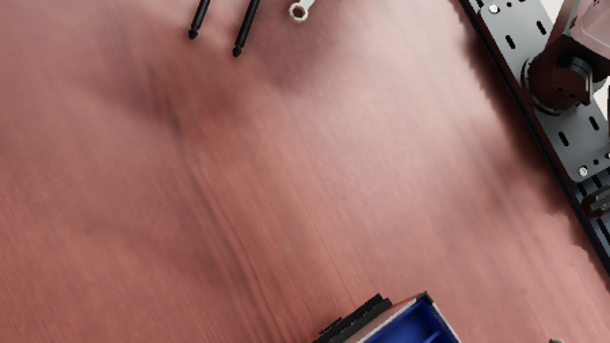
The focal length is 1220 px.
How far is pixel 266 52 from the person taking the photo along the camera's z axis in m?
1.17

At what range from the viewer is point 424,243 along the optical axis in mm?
1162

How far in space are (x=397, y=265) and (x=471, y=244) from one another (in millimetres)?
80

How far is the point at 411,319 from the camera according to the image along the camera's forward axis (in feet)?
3.29

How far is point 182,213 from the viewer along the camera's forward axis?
1102 millimetres

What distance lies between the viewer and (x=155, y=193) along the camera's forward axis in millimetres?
1100

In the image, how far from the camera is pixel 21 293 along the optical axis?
1.04 m

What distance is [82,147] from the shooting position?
109.2 cm

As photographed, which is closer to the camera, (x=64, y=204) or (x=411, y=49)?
(x=64, y=204)

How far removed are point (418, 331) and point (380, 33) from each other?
1.110ft

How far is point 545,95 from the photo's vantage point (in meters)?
1.17

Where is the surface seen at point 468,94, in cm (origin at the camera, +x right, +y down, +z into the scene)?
(16.4, -7.7, 121.7)

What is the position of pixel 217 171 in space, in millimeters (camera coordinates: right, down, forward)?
(-80, 0, 1122)

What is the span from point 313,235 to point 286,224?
0.03 metres

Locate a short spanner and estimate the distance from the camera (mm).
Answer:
(304, 3), 1184 mm

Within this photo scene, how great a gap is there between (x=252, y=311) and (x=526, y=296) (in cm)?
27.4

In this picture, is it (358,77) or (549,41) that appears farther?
(358,77)
